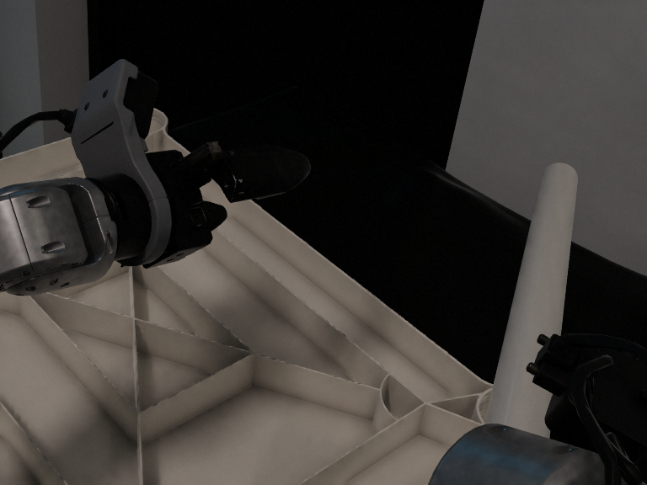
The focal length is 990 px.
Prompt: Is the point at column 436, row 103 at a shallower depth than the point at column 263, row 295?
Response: No.

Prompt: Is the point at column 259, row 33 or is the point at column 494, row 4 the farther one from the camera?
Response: The point at column 259, row 33.

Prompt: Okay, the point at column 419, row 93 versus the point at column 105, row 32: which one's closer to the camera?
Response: The point at column 419, row 93.

